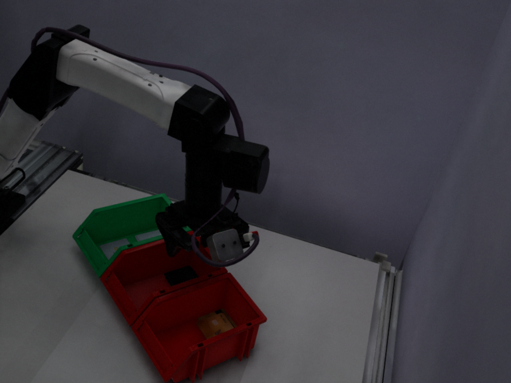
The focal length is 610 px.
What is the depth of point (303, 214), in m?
1.345
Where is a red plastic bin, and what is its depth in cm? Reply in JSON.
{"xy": [133, 286], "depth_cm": 108.2}
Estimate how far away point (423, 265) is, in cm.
108.1
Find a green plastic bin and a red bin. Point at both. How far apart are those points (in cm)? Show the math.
Green plastic bin: pixel (106, 217), depth ≈ 112.5 cm
Red bin: pixel (172, 345), depth ≈ 99.9 cm
Difference across the image ≈ 25.4 cm
Depth difference = 112.5 - 99.9 = 12.6 cm
Total distance = √(difference across the image² + depth difference²) = √(25.4² + 12.6²) = 28.4 cm
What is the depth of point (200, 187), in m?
0.907
